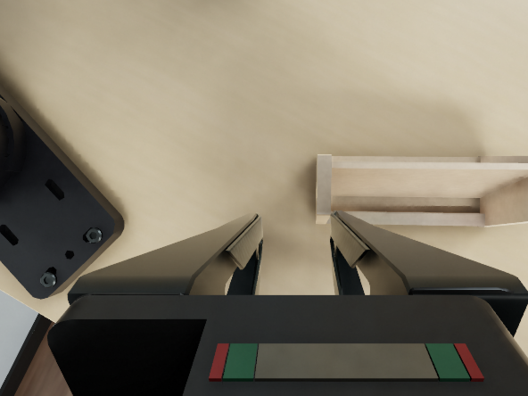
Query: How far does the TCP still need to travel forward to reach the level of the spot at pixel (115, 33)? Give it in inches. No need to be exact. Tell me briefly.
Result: Roughly 5 in.
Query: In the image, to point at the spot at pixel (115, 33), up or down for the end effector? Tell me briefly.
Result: Needs to go up.
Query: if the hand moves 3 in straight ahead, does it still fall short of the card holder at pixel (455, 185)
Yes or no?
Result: No.
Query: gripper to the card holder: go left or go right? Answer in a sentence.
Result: That's right.
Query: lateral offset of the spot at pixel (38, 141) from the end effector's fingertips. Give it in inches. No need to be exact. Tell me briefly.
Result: Close to 6 in to the left.
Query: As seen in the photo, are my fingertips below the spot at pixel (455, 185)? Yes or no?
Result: Yes.
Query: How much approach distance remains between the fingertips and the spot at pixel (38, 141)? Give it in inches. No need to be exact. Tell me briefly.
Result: About 3 in along the axis.
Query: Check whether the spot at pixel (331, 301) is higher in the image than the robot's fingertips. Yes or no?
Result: No.
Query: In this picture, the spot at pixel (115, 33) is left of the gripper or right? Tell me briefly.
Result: Left.
